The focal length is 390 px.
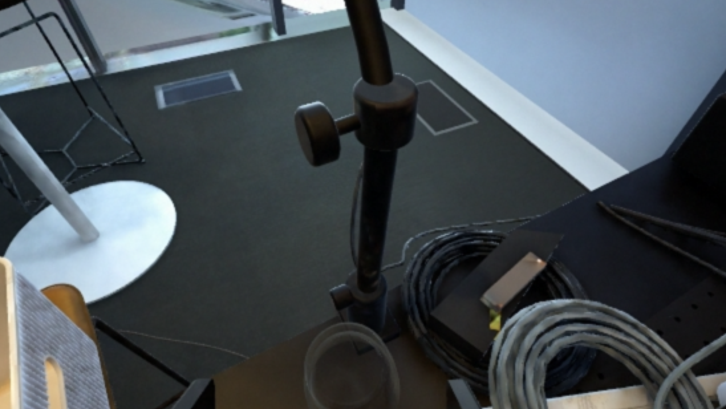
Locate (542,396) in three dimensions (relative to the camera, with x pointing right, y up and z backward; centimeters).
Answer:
(11.6, -12.4, -25.7)

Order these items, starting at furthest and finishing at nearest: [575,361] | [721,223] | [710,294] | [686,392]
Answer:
[721,223] → [710,294] → [575,361] → [686,392]

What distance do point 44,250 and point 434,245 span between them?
1.58 metres

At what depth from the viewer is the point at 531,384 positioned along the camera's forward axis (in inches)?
9.93

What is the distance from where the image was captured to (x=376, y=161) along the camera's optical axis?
207 mm

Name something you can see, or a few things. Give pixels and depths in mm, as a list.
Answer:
- dark box [519,262]: 351 mm
- black coil [486,238]: 409 mm
- clear tumbler [364,401]: 250 mm
- round table [117,242]: 1410 mm
- grey cable coil [508,405]: 244 mm

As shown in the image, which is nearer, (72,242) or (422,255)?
(422,255)

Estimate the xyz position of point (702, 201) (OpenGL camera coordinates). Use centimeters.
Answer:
(39.9, 0.5, -46.7)

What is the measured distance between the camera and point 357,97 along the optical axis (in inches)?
7.11

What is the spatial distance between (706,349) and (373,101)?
11.04 inches

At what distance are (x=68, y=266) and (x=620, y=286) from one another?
5.262 feet

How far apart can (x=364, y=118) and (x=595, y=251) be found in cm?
35.1

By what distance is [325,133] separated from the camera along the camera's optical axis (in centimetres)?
17.3

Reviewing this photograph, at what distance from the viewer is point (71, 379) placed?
33.2 centimetres

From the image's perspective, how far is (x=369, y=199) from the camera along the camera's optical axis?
0.23m

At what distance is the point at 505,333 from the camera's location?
281 millimetres

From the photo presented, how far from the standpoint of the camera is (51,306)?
364 mm

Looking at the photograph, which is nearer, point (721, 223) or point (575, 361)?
point (575, 361)
